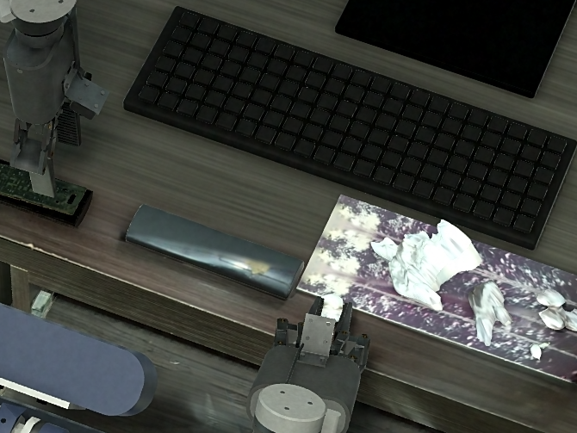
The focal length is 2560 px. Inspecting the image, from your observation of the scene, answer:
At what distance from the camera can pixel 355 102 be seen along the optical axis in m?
2.593

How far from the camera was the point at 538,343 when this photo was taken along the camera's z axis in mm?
2453

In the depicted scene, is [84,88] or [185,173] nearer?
[84,88]

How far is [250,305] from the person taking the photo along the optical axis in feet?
8.086

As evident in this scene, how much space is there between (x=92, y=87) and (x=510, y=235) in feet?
1.509

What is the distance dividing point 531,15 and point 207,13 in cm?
33.9

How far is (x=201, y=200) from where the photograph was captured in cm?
253.3

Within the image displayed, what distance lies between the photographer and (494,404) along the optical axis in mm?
2414

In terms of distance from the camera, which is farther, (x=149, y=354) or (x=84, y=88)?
(x=149, y=354)

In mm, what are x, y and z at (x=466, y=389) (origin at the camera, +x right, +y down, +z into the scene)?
(168, 164, 2422)

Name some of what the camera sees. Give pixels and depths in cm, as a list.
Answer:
- keyboard (240,91): 258.6 cm
- large white crumpled tissue (416,267): 247.4 cm
- dark elongated case (221,259): 247.5 cm

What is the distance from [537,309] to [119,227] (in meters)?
0.415

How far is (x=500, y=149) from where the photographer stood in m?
2.562

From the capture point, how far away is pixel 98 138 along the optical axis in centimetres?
257.1

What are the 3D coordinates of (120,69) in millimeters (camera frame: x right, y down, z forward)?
(-172, -150, 2623)

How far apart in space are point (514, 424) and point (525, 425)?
12mm

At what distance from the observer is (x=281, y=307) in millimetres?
2465

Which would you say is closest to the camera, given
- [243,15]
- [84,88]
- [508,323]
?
[84,88]
